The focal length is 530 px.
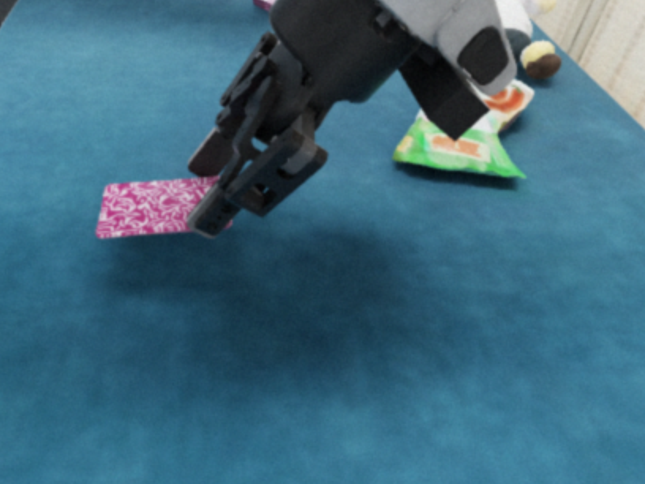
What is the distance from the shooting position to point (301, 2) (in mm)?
271

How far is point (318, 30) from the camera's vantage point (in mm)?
269

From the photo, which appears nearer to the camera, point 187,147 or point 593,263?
point 593,263

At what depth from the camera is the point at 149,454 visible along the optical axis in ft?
0.90

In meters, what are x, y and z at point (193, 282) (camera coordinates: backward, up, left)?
(-0.366, -0.028, 0.091)

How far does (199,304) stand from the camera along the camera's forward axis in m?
0.35

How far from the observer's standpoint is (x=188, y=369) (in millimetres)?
315

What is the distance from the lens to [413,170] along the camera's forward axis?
0.49 metres

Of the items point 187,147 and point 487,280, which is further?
point 187,147

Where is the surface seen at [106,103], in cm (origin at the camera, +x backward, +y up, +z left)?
(-52.5, 13.8, 21.6)

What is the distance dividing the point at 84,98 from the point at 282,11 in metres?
0.33

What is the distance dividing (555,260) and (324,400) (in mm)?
222

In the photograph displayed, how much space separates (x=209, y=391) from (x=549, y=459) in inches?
7.69

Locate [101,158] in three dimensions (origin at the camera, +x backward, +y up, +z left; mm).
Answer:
(-459, 73, 194)

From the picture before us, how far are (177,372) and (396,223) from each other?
0.689ft

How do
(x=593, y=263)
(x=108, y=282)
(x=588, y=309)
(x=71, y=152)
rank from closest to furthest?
(x=108, y=282), (x=588, y=309), (x=593, y=263), (x=71, y=152)

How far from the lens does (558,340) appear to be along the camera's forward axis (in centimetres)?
36.0

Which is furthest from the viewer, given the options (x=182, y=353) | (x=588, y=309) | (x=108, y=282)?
(x=588, y=309)

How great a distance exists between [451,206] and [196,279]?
0.22 m

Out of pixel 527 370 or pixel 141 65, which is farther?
pixel 141 65

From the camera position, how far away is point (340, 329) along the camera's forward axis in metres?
0.35

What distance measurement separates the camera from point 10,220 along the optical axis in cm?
39.3

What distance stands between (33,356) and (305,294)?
0.18 metres
